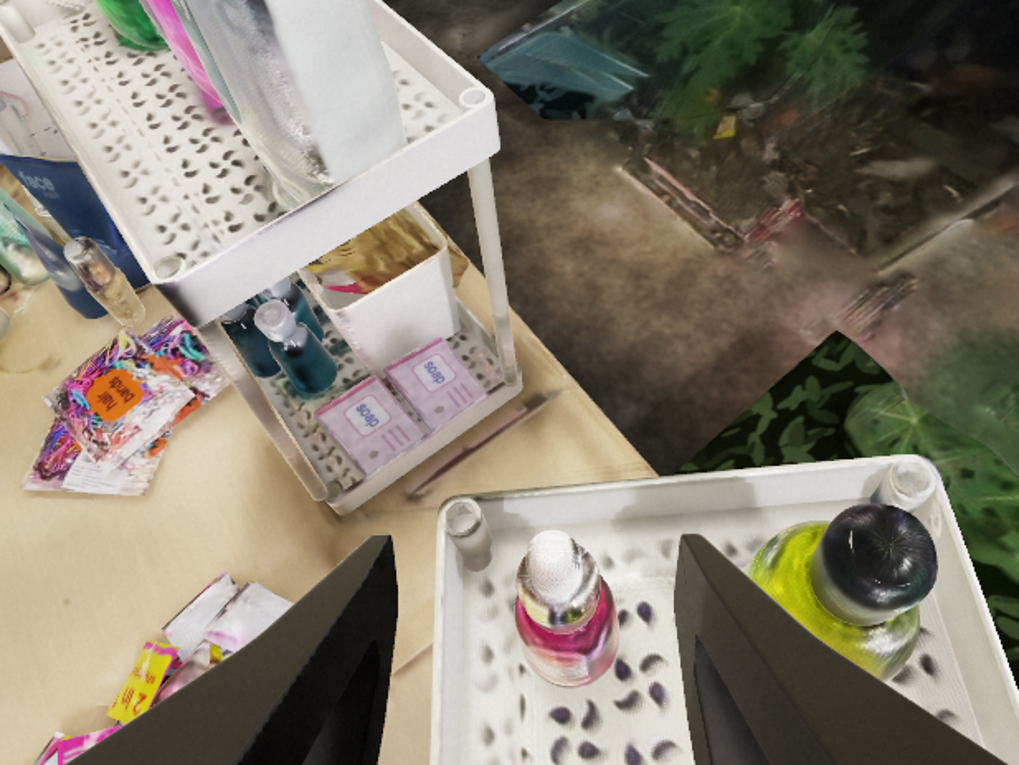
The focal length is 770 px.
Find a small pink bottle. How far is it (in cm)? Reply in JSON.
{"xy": [557, 589], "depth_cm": 18.7}
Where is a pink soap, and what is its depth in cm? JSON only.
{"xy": [440, 385], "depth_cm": 57.9}
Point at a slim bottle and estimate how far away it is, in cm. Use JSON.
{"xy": [99, 285], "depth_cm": 61.5}
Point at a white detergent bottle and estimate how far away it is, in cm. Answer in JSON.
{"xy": [329, 93], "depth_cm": 29.9}
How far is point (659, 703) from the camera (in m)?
0.249
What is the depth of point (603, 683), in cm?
25.4
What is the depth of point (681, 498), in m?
0.272
